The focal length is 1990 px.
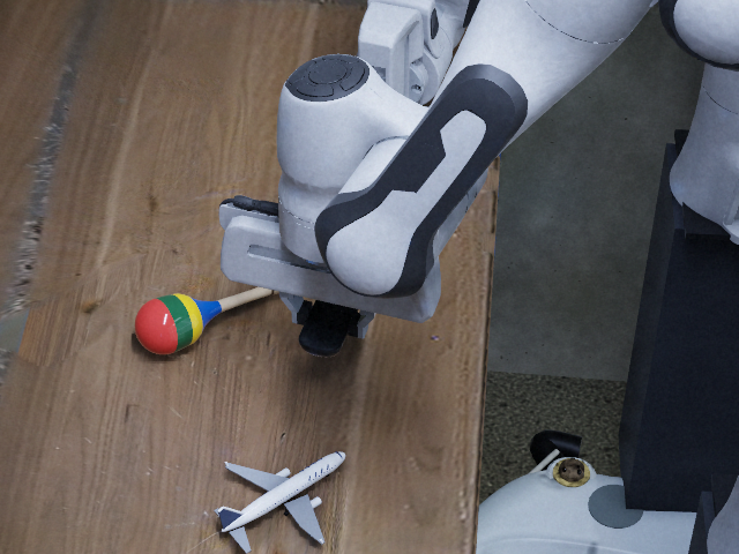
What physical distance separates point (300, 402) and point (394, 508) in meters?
0.157

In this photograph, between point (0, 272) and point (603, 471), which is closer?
point (0, 272)

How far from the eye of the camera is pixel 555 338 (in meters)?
3.060

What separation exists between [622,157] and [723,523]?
109.7cm

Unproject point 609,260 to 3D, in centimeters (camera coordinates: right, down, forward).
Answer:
(35.4, -2.5, 293.5)

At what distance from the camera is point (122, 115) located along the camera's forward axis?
7.275 ft

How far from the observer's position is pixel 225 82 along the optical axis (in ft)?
7.428

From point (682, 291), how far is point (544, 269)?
2.604 ft

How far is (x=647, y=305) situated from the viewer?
231.2 cm

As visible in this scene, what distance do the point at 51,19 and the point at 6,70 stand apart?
107 mm

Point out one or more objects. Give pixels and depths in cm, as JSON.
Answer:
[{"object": "white toy airplane", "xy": [229, 521], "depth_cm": 177.2}, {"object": "colourful toy maraca", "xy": [178, 312], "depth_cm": 192.5}]

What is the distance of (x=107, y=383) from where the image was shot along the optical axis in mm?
1927

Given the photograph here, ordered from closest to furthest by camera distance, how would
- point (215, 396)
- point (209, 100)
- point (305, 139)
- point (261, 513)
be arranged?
point (305, 139)
point (261, 513)
point (215, 396)
point (209, 100)

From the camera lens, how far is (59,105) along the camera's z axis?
7.310 feet

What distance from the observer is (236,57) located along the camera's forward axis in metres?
2.298

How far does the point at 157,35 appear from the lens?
2325 mm

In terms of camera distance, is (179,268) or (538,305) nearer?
(179,268)

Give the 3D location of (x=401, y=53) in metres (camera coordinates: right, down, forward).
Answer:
(0.030, -0.211, 1.879)
